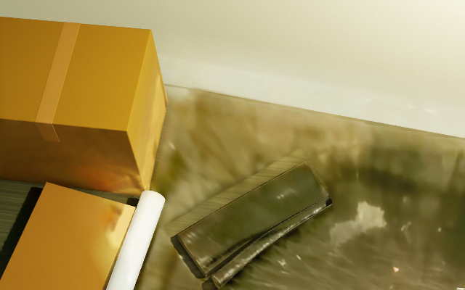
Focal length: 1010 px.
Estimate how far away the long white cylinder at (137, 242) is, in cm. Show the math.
True span ~ 6.4 cm
Edges: (125, 238), (148, 247)
Span in pixels = sqrt((148 - 125)**2 + (247 - 238)**2) = 25 px
Depth = focal length * true span / span in pixels = 1010 * 6.4 / 25 = 258.6 cm
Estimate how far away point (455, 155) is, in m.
2.807
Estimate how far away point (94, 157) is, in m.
2.611
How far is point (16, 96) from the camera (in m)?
2.538
